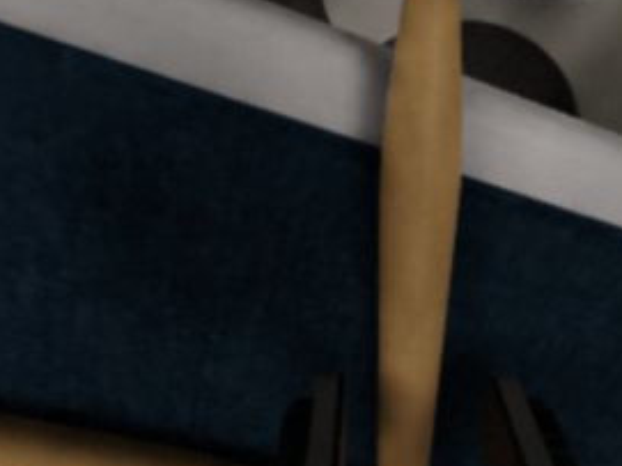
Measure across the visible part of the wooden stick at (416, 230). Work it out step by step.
True size ≈ 1.6 cm
Opposite edges: (379, 229), (454, 232)
Size in pixels = √((454 - 379)² + (232 - 229)²) = 75 px
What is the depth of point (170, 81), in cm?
10.1
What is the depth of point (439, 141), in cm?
8.9
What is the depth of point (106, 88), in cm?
10.1
